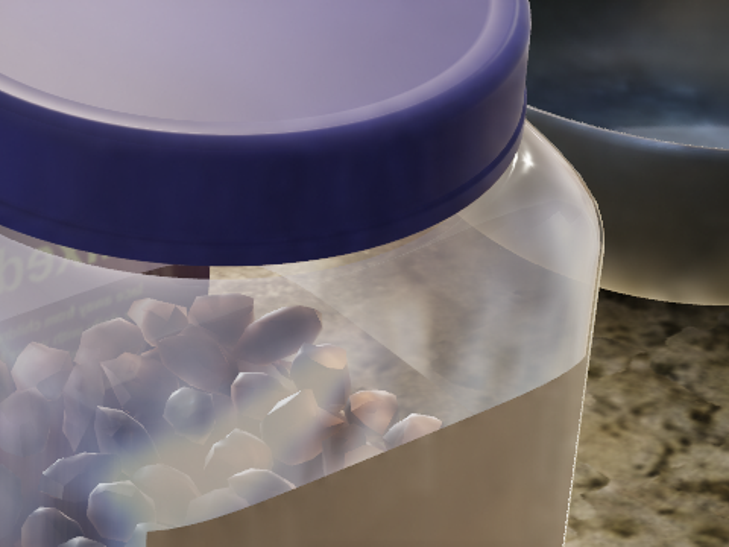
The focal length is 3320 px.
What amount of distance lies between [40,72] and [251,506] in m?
0.080

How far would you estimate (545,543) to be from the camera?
0.615 metres

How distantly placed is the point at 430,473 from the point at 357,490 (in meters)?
0.017

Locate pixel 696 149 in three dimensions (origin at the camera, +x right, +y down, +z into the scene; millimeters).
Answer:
(74, -28, 745)

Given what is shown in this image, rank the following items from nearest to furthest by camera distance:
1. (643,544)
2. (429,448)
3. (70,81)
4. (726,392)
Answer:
(70,81), (429,448), (643,544), (726,392)

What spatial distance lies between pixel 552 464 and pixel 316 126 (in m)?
0.101

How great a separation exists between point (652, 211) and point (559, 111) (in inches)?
4.87

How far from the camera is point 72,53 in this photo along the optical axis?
548mm

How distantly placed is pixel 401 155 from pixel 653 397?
25.1 cm

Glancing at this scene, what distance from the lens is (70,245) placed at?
0.539 metres

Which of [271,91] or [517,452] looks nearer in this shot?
[271,91]

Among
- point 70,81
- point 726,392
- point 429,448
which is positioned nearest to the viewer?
point 70,81

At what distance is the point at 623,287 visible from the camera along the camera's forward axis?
791 mm

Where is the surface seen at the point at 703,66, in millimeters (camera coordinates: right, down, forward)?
(92, -56, 898)

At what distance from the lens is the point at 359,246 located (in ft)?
1.785

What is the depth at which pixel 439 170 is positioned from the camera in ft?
1.800

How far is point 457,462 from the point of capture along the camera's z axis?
0.584 meters

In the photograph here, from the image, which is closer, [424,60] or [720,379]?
[424,60]

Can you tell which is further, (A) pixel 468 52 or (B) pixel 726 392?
(B) pixel 726 392

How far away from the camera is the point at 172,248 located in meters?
0.535

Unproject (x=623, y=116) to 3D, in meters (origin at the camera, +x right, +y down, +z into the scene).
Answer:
(0.068, -0.042, 0.878)

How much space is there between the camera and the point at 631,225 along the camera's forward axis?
0.762 metres

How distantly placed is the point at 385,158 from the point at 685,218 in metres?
0.229
